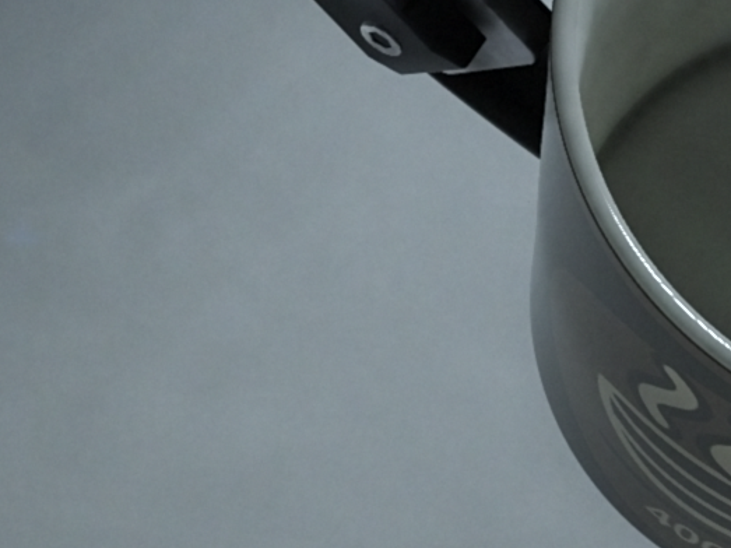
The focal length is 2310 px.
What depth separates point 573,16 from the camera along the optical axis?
0.247 metres

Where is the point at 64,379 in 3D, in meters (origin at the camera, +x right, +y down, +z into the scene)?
(-0.051, 0.018, 0.404)

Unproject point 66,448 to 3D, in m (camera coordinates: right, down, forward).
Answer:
(-0.051, 0.029, 0.399)

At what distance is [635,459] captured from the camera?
28.9cm

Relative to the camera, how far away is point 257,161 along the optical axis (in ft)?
1.374

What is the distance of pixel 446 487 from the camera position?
393mm

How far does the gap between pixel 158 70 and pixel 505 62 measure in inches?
6.20

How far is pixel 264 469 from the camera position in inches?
15.57

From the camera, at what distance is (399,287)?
16.05 inches

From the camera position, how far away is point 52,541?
39.2 centimetres

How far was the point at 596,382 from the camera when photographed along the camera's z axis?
28.1 cm

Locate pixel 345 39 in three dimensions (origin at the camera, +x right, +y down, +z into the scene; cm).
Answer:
(-0.4, -4.3, 42.8)

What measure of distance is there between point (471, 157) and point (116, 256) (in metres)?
0.066

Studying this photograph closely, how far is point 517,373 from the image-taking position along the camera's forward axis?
15.75 inches
